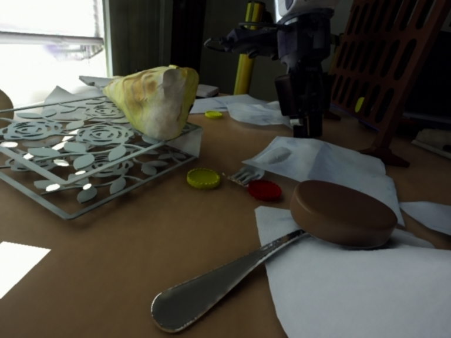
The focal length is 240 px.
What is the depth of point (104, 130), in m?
0.228
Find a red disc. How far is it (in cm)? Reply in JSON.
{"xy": [255, 188], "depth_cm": 24.1}
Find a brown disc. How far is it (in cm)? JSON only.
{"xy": [354, 208], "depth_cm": 16.6}
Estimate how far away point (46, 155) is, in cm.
17.5
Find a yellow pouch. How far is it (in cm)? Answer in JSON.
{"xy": [161, 98], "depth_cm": 19.2}
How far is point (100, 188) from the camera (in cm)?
21.2
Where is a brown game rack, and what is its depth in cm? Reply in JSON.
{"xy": [364, 30], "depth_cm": 44.9}
